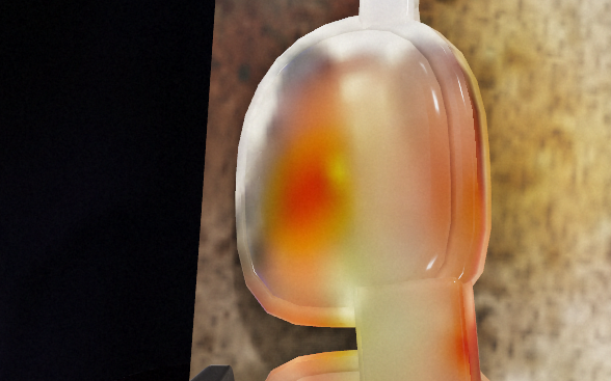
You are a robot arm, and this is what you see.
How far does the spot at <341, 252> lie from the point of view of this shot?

15.2 cm

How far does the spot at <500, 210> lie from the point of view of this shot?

16.9 cm

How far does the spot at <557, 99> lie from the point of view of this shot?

17.0 cm

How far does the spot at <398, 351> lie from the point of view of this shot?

14.6 cm

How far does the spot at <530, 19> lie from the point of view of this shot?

17.2 cm

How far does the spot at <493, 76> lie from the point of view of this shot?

17.1 cm

